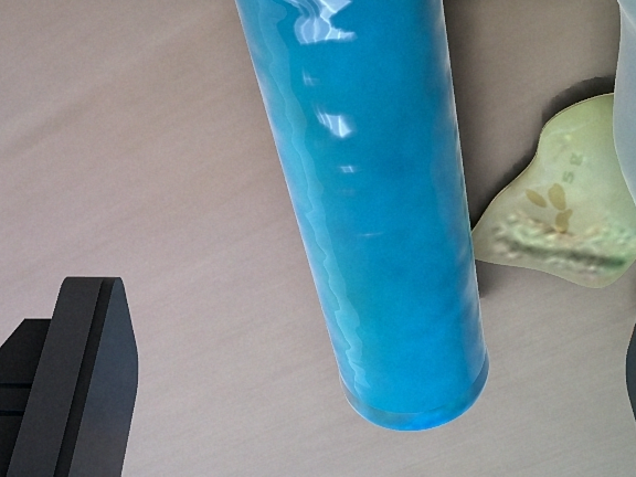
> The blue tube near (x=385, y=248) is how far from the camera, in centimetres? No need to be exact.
The estimated depth of the blue tube near (x=385, y=248) from the camera is 24 cm.
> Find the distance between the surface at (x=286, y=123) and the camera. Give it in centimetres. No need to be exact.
Relative to the camera, the surface at (x=286, y=123) sits at a depth of 23 cm.
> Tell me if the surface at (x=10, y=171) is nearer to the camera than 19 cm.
no
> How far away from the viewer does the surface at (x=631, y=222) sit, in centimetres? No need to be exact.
In this image, the depth of the surface at (x=631, y=222) is roughly 29 cm.
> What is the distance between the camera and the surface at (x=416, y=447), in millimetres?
The camera sees the surface at (x=416, y=447) at a depth of 377 mm.
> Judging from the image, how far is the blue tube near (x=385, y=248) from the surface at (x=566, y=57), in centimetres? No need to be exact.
The segment joining the blue tube near (x=385, y=248) and the surface at (x=566, y=57) has a length of 7 cm.
